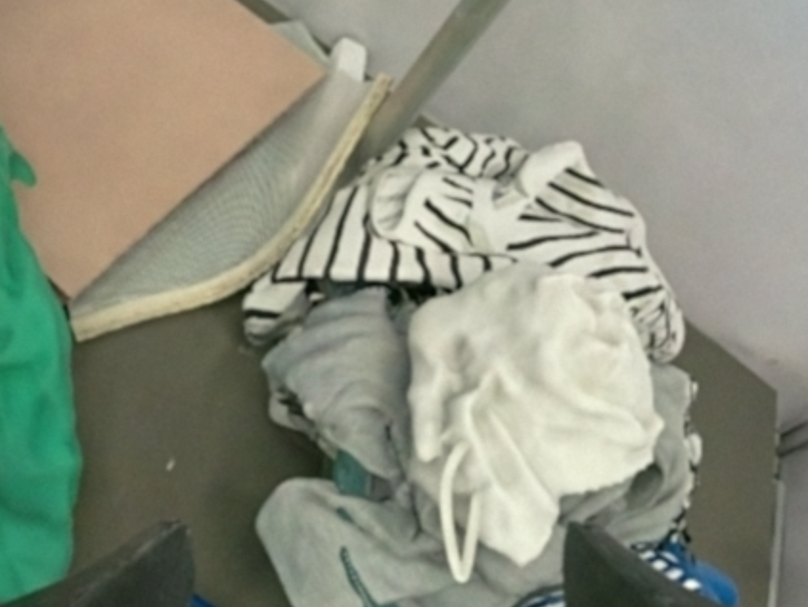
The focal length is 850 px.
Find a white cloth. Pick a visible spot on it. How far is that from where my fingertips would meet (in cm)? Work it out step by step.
Where the fingertips would meet: pixel (386, 529), depth ≈ 13.5 cm
White cloth: pixel (552, 343), depth ≈ 40.5 cm
Ahead = object depth - fingertip depth = 40.5 - 13.5 = 27.0 cm
Right of the fingertips ≈ 7.7 cm
Down from the fingertips ≈ 0.7 cm
Total distance = sqrt(ahead^2 + right^2 + down^2) = sqrt(27.0^2 + 7.7^2 + 0.7^2) = 28.1 cm
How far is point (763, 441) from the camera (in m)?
0.778
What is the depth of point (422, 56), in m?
0.495
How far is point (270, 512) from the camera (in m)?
0.412
